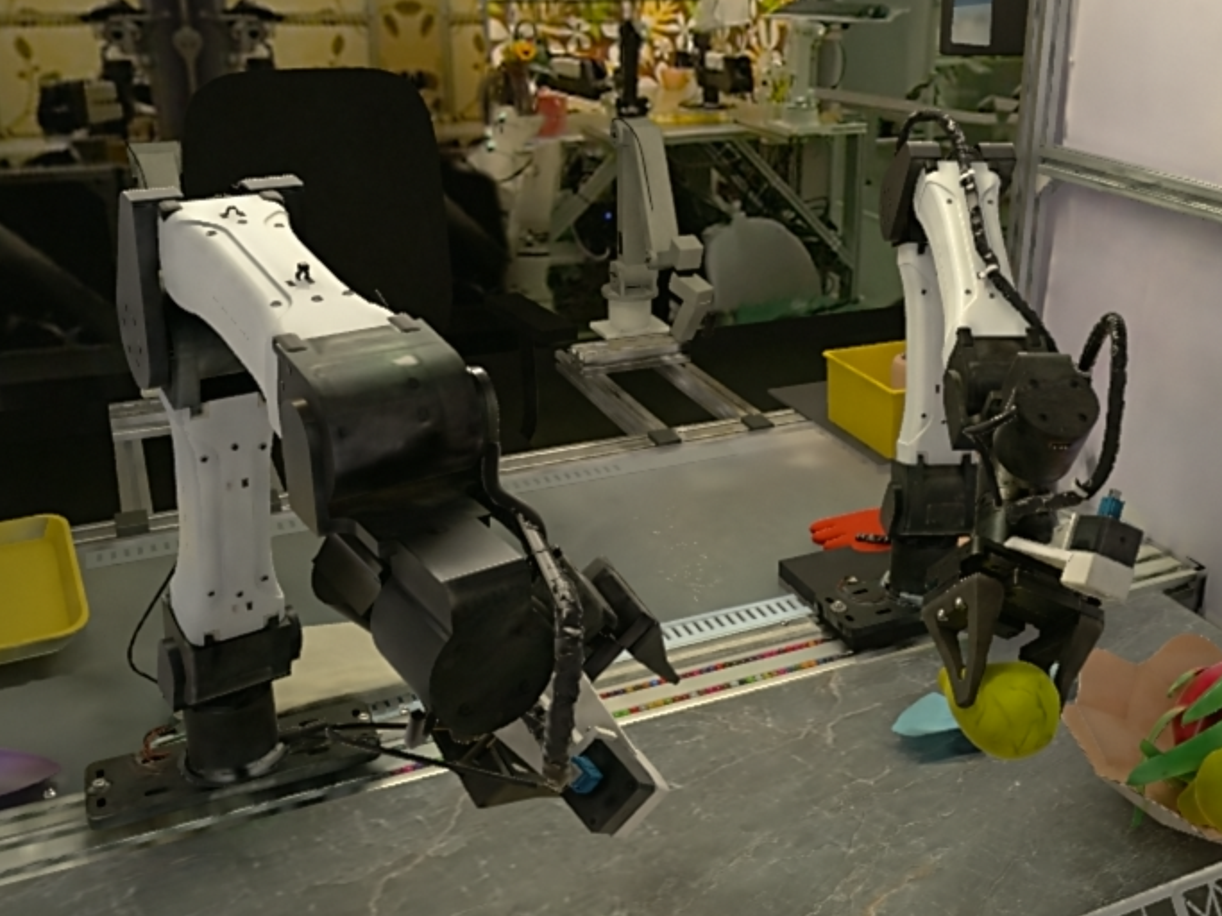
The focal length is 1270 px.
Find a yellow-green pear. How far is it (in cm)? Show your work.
Pixel: (1011, 693)
Endpoints: (950, 711), (1059, 711)
Size in the image = 1059 − 950 = 109 px
Actual size ≈ 6.7 cm
Depth = focal length × actual size ÷ size in the image = 1270 × 6.7 ÷ 109 = 78.1 cm
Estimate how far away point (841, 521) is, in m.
1.344
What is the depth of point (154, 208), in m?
0.663
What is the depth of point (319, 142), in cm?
231.1
